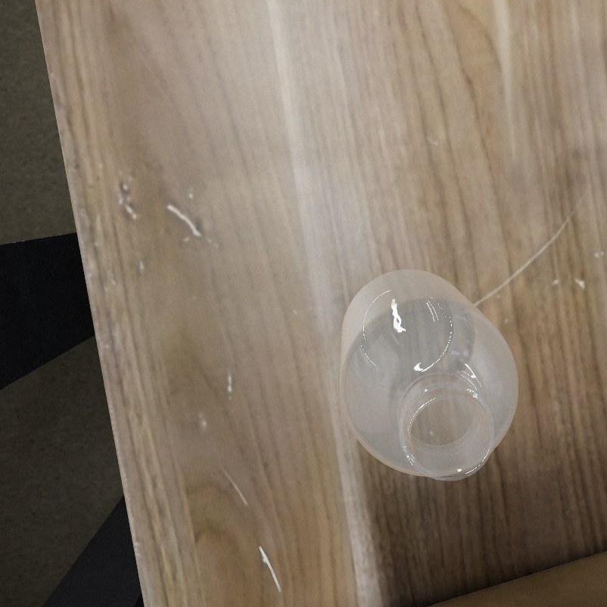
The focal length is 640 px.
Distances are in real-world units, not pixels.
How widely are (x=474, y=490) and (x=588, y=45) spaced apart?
0.23 meters

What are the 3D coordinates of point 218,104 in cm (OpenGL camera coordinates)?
(-4.0, 9.6, -30.1)

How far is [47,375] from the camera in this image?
126.3 cm

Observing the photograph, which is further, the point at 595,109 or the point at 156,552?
the point at 156,552

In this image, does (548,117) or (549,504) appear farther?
(549,504)

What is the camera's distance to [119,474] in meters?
1.29

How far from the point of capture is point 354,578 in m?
0.34

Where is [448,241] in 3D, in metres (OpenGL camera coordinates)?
(0.071, 0.031, -0.305)

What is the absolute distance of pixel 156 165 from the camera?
0.31 m

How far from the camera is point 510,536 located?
1.083 ft

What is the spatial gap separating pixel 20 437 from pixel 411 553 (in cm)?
112.4

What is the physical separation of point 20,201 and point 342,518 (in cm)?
106.6

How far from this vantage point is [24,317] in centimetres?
72.6

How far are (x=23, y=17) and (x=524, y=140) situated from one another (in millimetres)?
1134

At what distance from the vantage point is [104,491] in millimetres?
1296

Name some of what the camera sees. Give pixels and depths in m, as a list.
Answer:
- clear bottle (427, 371): 0.197 m

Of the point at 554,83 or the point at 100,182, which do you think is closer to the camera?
the point at 554,83

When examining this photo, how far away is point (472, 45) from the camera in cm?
28.7
